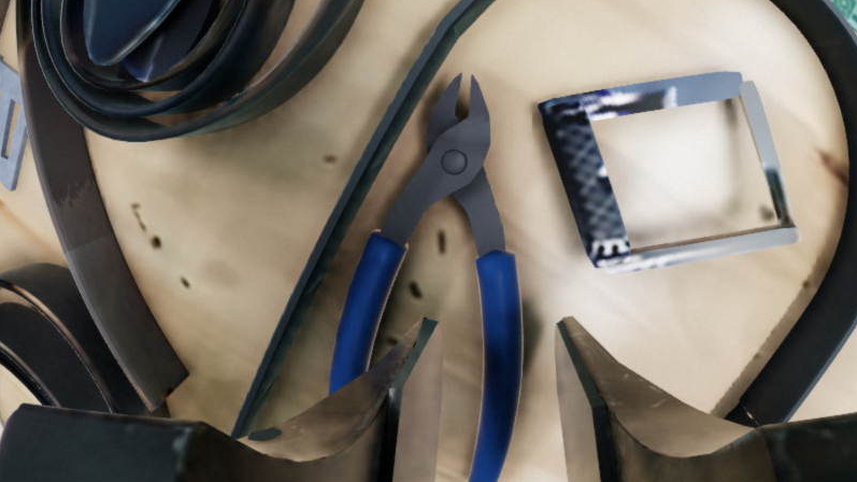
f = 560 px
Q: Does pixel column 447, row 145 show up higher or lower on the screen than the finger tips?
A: Higher
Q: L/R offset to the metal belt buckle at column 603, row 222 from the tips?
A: Right 2.9 cm
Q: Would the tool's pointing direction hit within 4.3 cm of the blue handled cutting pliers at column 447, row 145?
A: Yes
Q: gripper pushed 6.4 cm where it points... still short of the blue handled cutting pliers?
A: No
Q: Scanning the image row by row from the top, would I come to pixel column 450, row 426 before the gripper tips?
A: No
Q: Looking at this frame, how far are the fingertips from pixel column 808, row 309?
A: Approx. 10.4 cm
